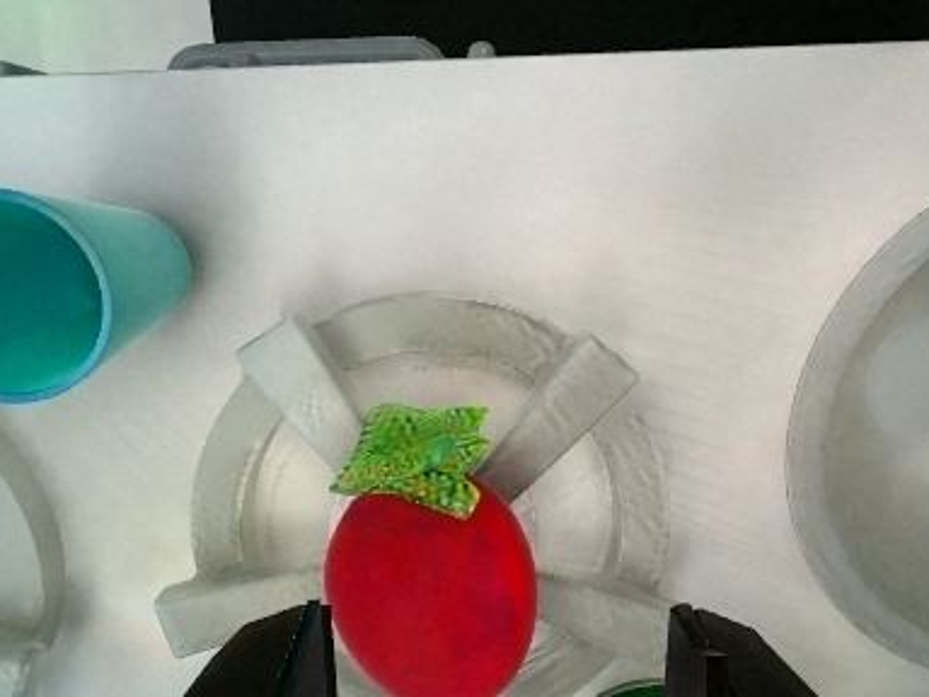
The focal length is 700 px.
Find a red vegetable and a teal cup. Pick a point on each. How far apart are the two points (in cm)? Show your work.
Red vegetable: at (405, 528), depth ≈ 14.5 cm
Teal cup: at (18, 308), depth ≈ 15.7 cm
Offset across the image ≈ 9.9 cm
Depth offset = 15.7 − 14.5 = 1.2 cm
Distance = √(offset across the image² + depth offset²) = √(9.9² + 1.2²) = 10.0 cm
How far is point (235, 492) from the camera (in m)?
0.185
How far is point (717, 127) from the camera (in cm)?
18.2
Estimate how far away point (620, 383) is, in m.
0.169
